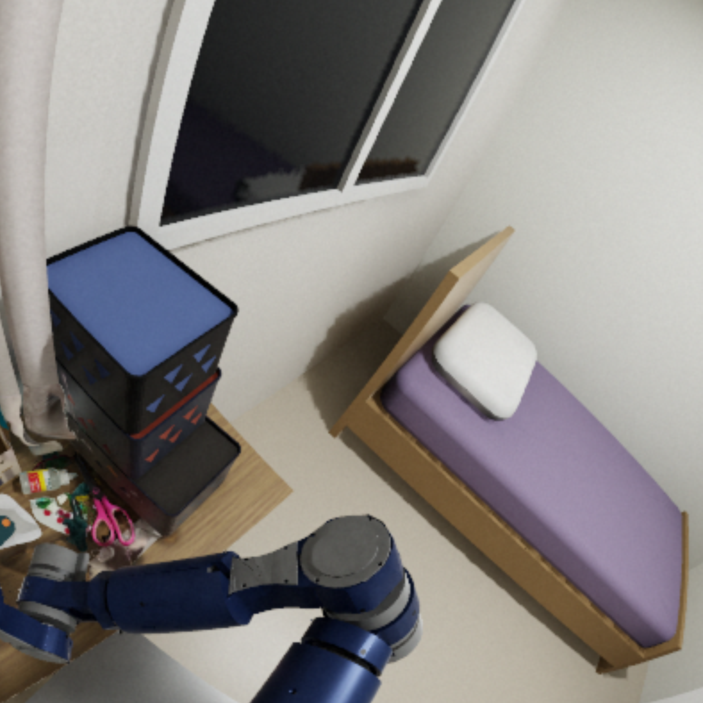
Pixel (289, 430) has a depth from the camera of 1.77 m.
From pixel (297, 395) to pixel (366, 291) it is 0.57 m.
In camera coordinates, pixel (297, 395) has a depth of 1.91 m.
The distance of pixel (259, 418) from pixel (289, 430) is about 0.14 m.
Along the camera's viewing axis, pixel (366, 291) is 1.86 m out.
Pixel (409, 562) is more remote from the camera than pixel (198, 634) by 0.52 m.
